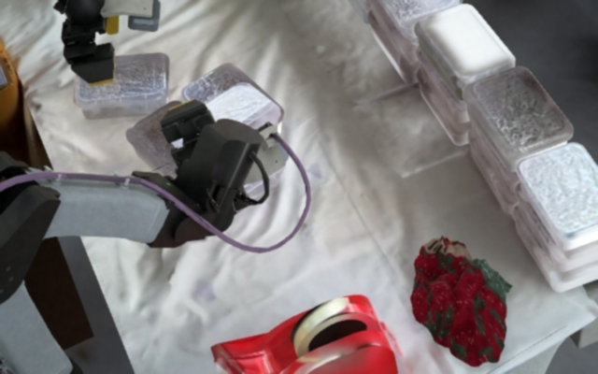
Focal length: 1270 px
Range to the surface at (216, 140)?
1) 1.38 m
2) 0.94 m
1
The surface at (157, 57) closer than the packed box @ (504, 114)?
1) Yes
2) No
2
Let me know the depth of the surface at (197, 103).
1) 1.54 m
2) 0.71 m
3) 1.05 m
1
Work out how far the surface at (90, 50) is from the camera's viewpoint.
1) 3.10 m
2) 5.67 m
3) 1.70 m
3
